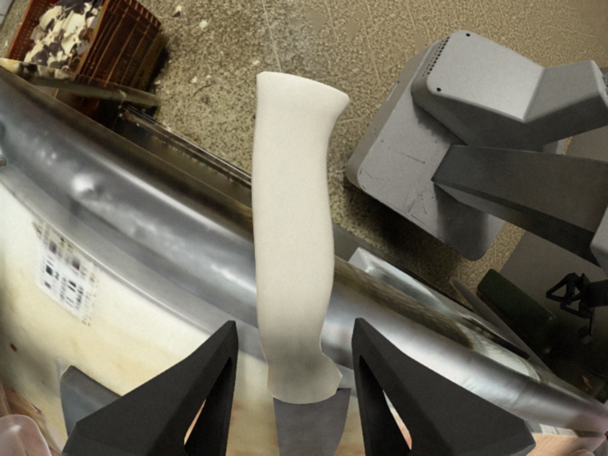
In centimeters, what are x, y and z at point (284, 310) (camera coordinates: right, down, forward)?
(-0.7, 2.8, 9.7)

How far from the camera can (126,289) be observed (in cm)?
11.0

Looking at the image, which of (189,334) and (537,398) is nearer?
(189,334)

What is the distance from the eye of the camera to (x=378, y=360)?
76 millimetres

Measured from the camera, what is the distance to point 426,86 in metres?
0.570

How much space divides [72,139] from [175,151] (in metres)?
0.674

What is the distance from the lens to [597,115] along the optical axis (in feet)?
1.025

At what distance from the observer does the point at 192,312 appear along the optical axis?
119mm

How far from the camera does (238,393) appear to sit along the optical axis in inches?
5.01

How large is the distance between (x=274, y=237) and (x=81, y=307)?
0.112 metres

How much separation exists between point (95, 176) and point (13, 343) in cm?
15.2

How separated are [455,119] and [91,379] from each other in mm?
771

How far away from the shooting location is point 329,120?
0.082 metres

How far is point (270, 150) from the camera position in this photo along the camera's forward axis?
0.082 metres

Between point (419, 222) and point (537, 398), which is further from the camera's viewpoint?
point (419, 222)

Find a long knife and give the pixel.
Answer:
(307, 119)

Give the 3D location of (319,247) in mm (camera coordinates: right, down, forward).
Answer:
(5, 6, 92)

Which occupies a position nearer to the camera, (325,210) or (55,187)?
(325,210)
